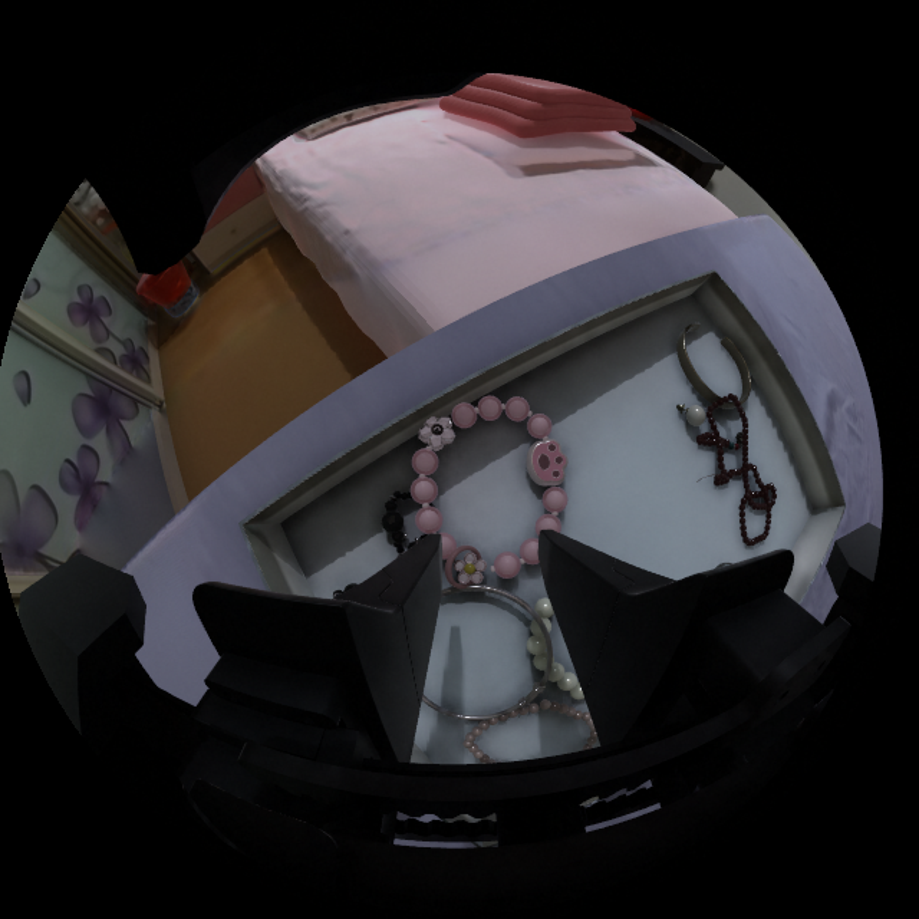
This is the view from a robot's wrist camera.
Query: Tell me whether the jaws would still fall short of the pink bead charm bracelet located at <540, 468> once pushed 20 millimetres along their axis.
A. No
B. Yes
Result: B
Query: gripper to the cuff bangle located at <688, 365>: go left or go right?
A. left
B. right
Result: B
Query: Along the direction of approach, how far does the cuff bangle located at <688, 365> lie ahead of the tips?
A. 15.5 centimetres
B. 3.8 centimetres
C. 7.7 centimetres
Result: C
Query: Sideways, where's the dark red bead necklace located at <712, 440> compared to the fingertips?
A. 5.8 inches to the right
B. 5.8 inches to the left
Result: A
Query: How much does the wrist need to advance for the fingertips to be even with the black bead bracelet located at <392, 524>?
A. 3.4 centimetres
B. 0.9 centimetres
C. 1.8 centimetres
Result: A
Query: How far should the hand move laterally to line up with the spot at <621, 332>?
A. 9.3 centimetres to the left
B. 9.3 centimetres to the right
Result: B
